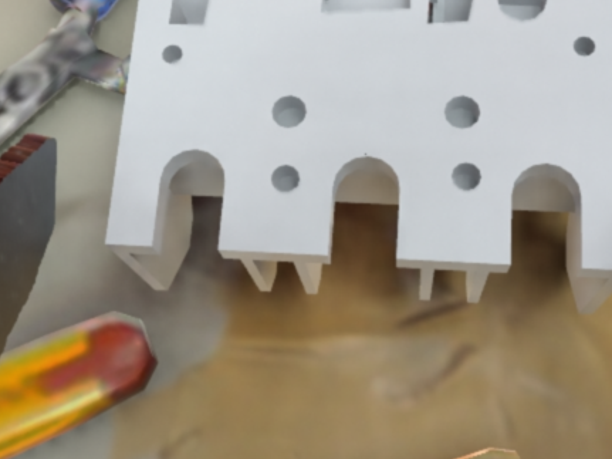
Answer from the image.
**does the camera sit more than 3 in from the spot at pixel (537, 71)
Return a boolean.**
true

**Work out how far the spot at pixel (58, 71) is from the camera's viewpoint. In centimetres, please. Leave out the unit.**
20.6

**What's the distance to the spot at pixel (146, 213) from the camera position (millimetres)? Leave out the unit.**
145

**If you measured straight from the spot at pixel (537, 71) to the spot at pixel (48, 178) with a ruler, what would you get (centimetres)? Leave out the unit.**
7.1

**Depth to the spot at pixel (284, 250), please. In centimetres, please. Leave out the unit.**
14.2

